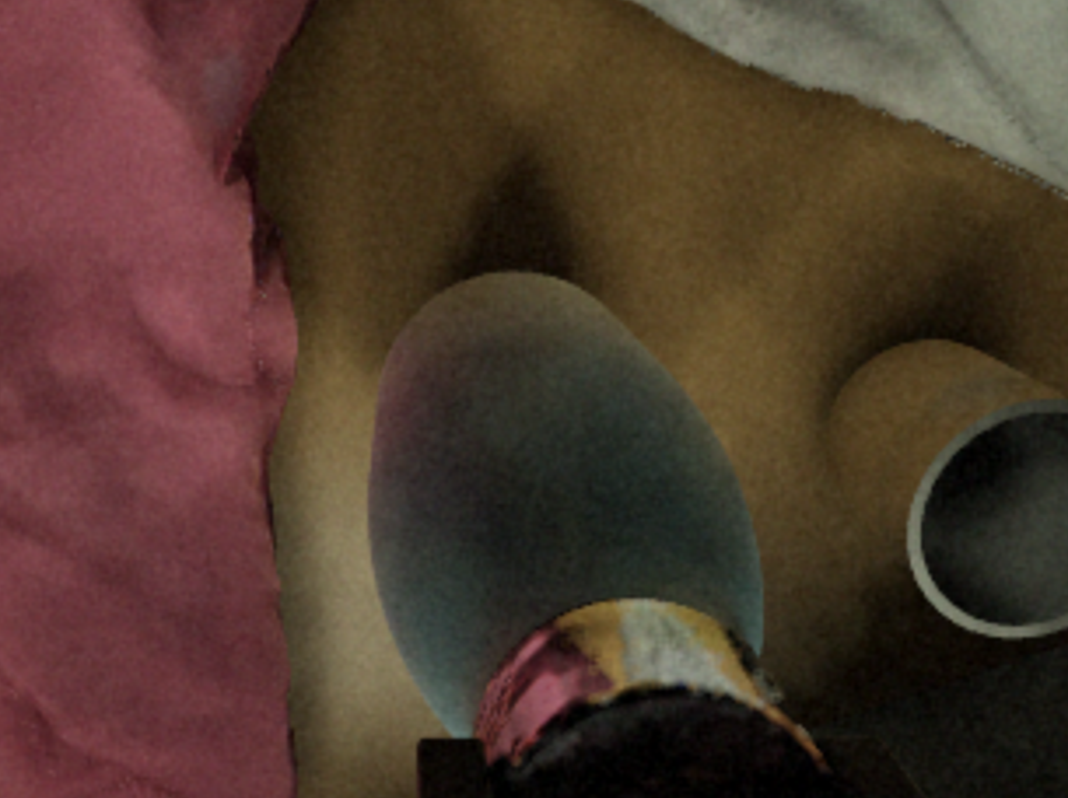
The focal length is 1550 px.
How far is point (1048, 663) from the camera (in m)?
1.284
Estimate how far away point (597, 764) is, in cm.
15.3
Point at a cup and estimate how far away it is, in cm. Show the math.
Location: (926, 460)
Opposite edges: (931, 603), (1036, 381)
Apparent span = √((1036 − 931)² + (603 − 381)²) = 246 px
Physical span ≈ 6.1 cm
Distance from the camera = focal length × physical span / apparent span = 1550 × 6.1 / 246 = 38.4 cm
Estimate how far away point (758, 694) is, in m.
0.157
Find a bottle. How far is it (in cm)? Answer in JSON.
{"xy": [555, 516], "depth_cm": 20.8}
